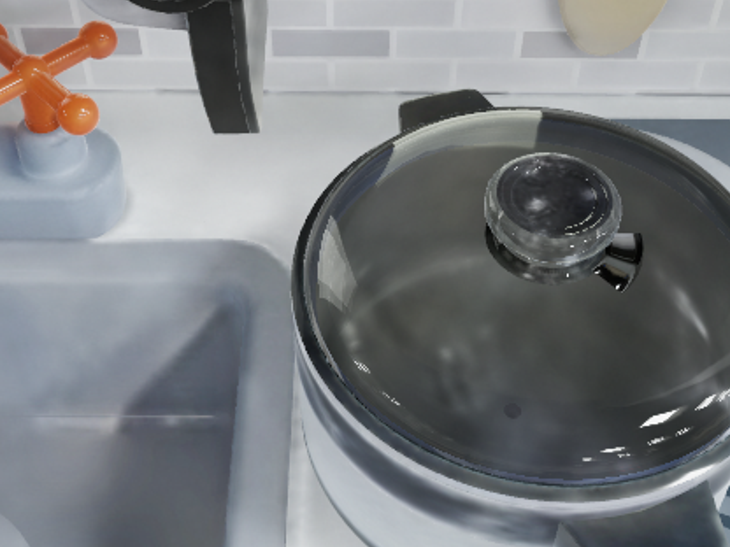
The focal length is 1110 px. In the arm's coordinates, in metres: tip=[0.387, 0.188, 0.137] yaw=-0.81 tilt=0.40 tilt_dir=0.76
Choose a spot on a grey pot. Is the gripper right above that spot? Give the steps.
Grey pot: at (430, 530)
Going straight down, the gripper lands at: (504, 421)
Error right in the picture ≈ -0.014 m
Error up in the picture ≈ -0.005 m
Picture right, in the arm's axes = (cos(yaw), sin(yaw)) = (cos(-0.81), sin(-0.81)) = (0.689, -0.724)
Picture up, in the arm's axes = (-sin(yaw), cos(yaw)) = (0.724, 0.689)
Move = error right × picture right + error up × picture up = -0.014 × (0.689, -0.724) + (-0.005) × (0.724, 0.689) = (-0.013, 0.007) m
Goal = tip + move = (0.387, 0.188) + (-0.013, 0.007) = (0.374, 0.195) m
Distance to move = √((-0.013)² + 0.007²) = 0.015 m
Lined up (within 0.02 m)? 0.015 < 0.02, so yes
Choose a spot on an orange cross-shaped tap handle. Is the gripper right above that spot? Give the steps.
Orange cross-shaped tap handle: at (48, 116)
Going straight down, the gripper lands at: (504, 421)
Error right in the picture ≈ -0.128 m
Error up in the picture ≈ 0.126 m
Picture right, in the arm's axes = (cos(yaw), sin(yaw)) = (cos(-0.81), sin(-0.81)) = (0.689, -0.724)
Picture up, in the arm's axes = (-sin(yaw), cos(yaw)) = (0.724, 0.689)
Move = error right × picture right + error up × picture up = -0.128 × (0.689, -0.724) + 0.126 × (0.724, 0.689) = (0.003, 0.179) m
Goal = tip + move = (0.387, 0.188) + (0.003, 0.179) = (0.390, 0.367) m
Distance to move = √(0.003² + 0.179²) = 0.179 m
Lined up (within 0.02 m)? 0.179 ≥ 0.02, so no
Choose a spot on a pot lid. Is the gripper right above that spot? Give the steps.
Pot lid: at (560, 256)
Going straight down, the gripper lands at: (504, 421)
Error right in the picture ≈ 0.013 m
Error up in the picture ≈ 0.033 m
Picture right, in the arm's axes = (cos(yaw), sin(yaw)) = (cos(-0.81), sin(-0.81)) = (0.689, -0.724)
Picture up, in the arm's axes = (-sin(yaw), cos(yaw)) = (0.724, 0.689)
Move = error right × picture right + error up × picture up = 0.013 × (0.689, -0.724) + 0.033 × (0.724, 0.689) = (0.033, 0.013) m
Goal = tip + move = (0.387, 0.188) + (0.033, 0.013) = (0.420, 0.201) m
Distance to move = √(0.033² + 0.013²) = 0.035 m
Lined up (within 0.02 m)? 0.035 ≥ 0.02, so no
